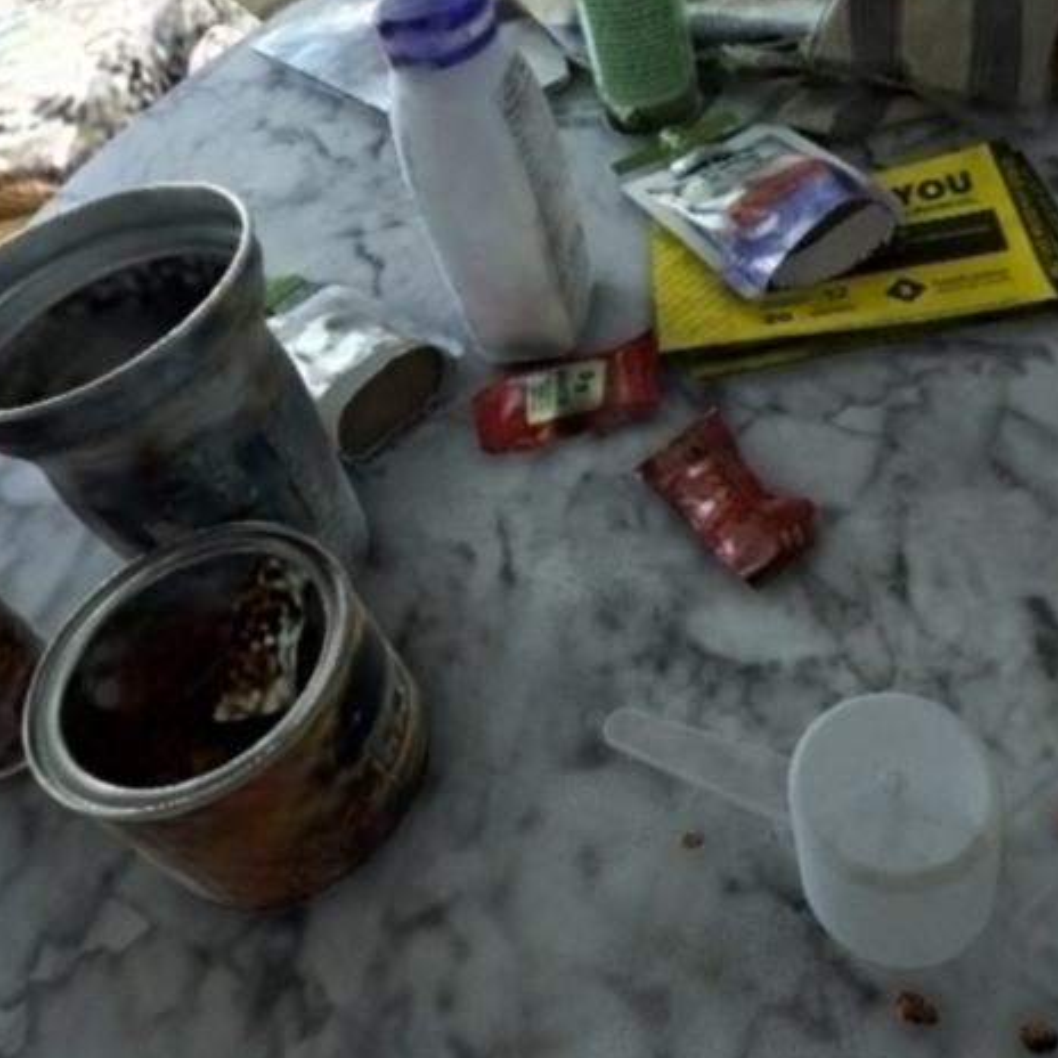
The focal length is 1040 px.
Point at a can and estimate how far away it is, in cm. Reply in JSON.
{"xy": [131, 664], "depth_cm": 29.8}
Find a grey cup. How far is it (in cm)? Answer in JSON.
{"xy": [62, 359], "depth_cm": 31.5}
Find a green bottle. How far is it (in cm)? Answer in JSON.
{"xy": [644, 69], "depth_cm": 48.0}
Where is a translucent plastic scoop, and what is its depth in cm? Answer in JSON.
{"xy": [915, 879], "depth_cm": 20.7}
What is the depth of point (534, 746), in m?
0.297
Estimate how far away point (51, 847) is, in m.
0.306
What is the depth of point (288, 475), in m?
0.306
